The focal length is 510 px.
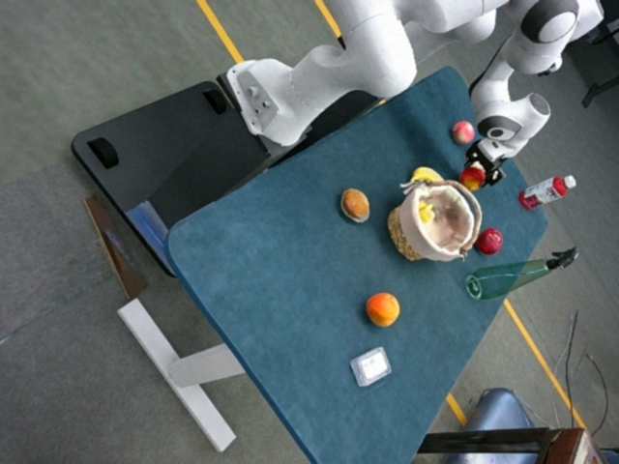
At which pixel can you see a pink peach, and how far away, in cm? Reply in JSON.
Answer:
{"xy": [461, 131], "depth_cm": 165.2}

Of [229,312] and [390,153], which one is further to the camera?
[390,153]

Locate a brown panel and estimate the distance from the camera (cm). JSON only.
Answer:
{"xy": [134, 278], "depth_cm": 169.6}

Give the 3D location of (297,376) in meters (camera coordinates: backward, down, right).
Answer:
(-1.011, 0.289, -0.024)

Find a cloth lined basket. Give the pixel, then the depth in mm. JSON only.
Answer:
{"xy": [418, 237], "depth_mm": 1224}

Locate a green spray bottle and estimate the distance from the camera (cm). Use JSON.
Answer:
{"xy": [481, 286], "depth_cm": 140.6}

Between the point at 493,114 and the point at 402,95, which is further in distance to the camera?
the point at 402,95

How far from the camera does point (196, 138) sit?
1.95 metres

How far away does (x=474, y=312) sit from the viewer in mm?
1440

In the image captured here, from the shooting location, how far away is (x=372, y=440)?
1.07m

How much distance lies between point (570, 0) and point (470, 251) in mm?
786

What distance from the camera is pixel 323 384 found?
41.05 inches

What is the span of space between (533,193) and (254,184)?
1138mm

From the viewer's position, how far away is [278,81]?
109.8 centimetres

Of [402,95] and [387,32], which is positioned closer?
[387,32]

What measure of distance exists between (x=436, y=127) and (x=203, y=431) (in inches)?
49.66

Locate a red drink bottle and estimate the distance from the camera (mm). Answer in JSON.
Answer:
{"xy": [530, 194], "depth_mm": 1799}

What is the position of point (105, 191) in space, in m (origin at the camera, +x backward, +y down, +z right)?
(-1.667, -0.132, -0.671)

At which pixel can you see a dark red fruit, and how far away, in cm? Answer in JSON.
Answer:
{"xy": [491, 241], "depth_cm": 151.8}

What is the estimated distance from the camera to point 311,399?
1013 mm

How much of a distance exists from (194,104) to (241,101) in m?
0.93

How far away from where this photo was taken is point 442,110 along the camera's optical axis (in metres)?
1.72

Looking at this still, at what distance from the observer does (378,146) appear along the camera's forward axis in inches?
56.29
